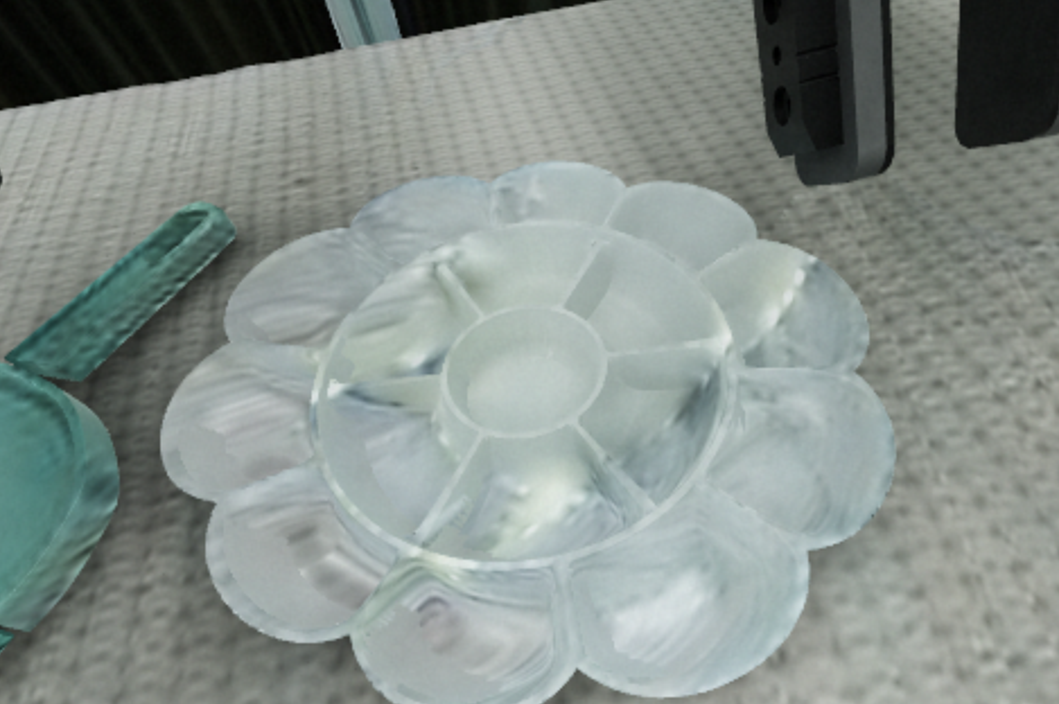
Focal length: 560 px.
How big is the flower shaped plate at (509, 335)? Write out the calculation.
True span ≈ 15.8 cm
Edges: (180, 488), (875, 392)
Apparent span = √((875 - 180)² + (488 - 392)²) = 702 px
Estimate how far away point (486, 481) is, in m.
0.135
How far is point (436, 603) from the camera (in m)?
0.122
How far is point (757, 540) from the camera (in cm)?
11.2
